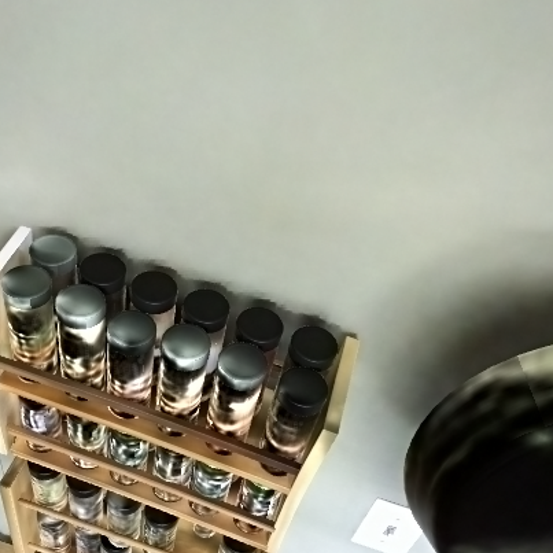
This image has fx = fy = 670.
Looking at the spot at x=524, y=36 and the spot at x=147, y=110, the camera sits closer to the spot at x=524, y=36.
Of the pair the spice rack jar at x=299, y=417 and the spot at x=389, y=51, the one farther out is the spice rack jar at x=299, y=417.
The distance between the lens and the spot at x=417, y=268 is 53.9 cm.
The spot at x=417, y=25 appears at a camera distance of 42.2 cm.
Along the camera's viewing axis, the spot at x=552, y=446 is 41.4 cm out.
